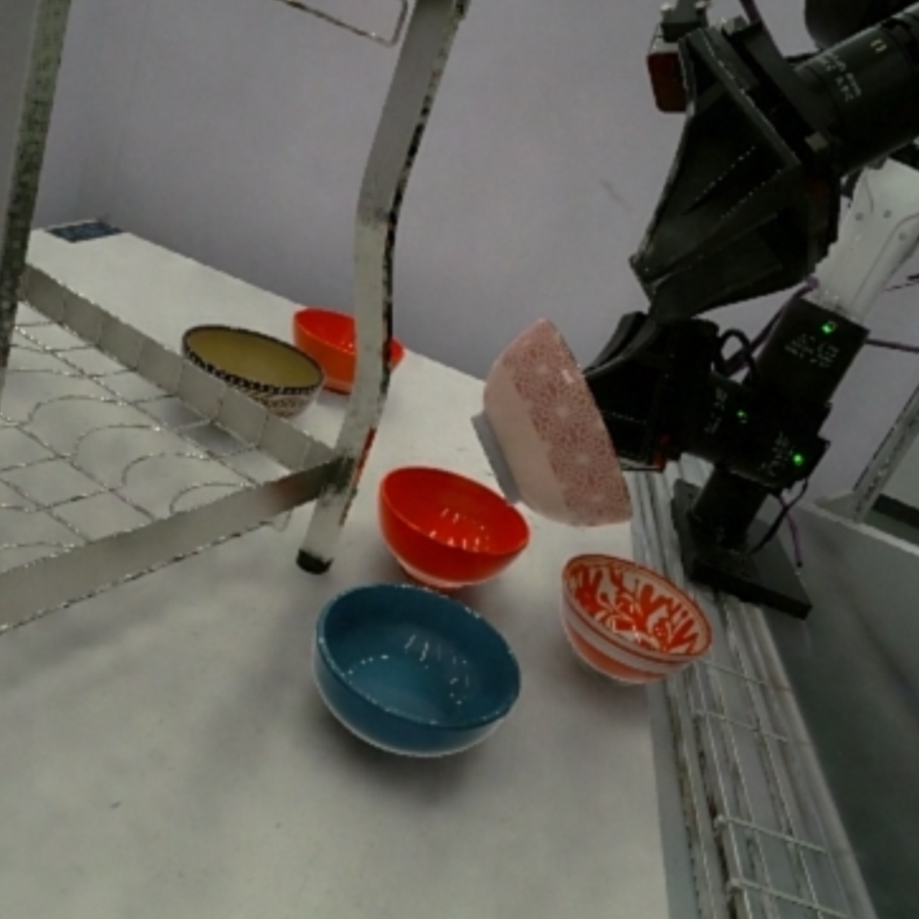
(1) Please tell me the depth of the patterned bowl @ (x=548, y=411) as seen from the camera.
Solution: Estimated at 0.394 m.
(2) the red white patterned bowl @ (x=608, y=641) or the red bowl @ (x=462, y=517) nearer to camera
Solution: I'd say the red white patterned bowl.
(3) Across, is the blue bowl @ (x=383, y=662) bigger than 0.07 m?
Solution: yep
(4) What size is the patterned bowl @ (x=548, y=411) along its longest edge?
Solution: It measures roughly 0.099 m.
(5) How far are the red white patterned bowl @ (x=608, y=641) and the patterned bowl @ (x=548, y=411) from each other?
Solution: The distance is about 0.199 m.
